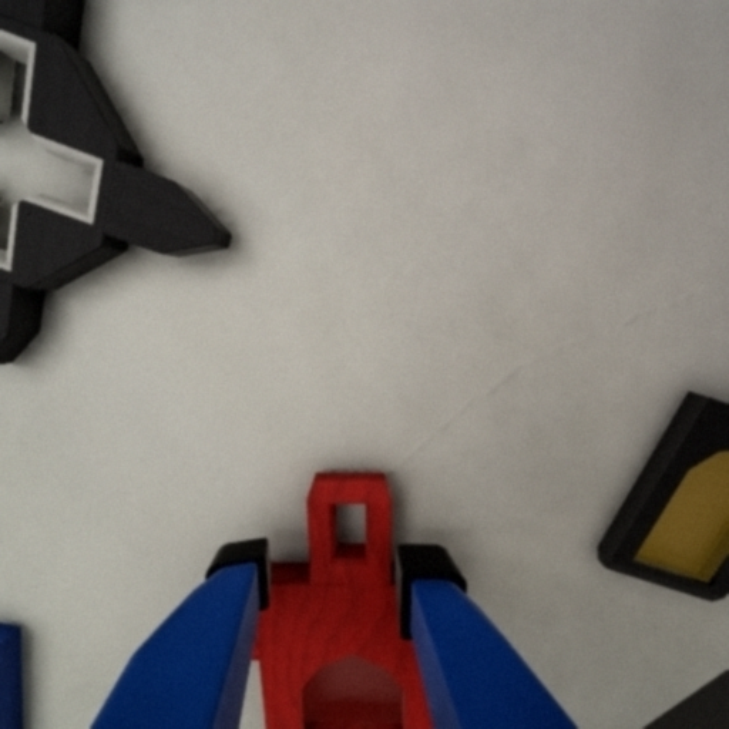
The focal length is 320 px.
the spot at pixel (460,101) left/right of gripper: Right
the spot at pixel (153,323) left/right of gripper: Left
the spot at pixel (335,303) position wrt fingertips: Left 0 cm, up 6 cm, forward 1 cm
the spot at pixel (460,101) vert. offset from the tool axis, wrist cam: Up 10 cm
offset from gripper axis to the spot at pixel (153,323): Left 4 cm, up 5 cm
